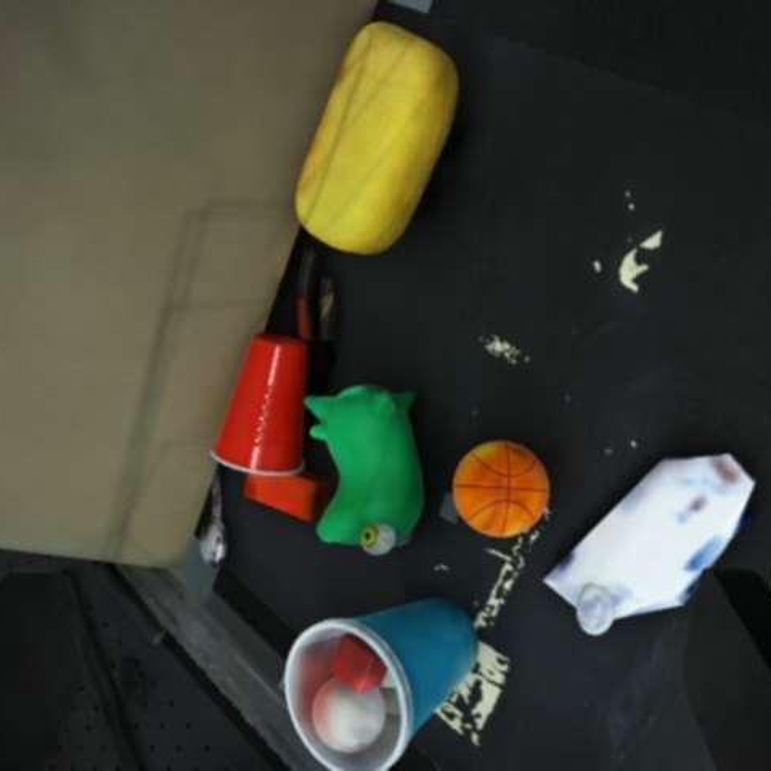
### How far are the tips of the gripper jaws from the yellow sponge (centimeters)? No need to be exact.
42cm

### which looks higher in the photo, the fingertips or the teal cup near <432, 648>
The fingertips

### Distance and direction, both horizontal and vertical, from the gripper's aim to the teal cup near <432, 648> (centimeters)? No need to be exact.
Right by 2cm; down by 28cm

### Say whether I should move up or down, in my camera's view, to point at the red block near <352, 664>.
Down

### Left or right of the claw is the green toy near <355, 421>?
Left

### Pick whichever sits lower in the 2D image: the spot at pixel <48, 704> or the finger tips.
The spot at pixel <48, 704>

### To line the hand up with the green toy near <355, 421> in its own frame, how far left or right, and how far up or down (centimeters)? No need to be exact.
Left by 3cm; down by 17cm

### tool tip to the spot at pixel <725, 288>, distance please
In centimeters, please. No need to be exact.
40cm

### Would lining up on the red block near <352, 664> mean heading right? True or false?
False

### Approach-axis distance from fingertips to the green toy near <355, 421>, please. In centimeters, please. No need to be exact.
38cm

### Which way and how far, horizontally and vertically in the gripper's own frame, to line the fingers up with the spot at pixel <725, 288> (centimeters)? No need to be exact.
Right by 19cm; down by 6cm

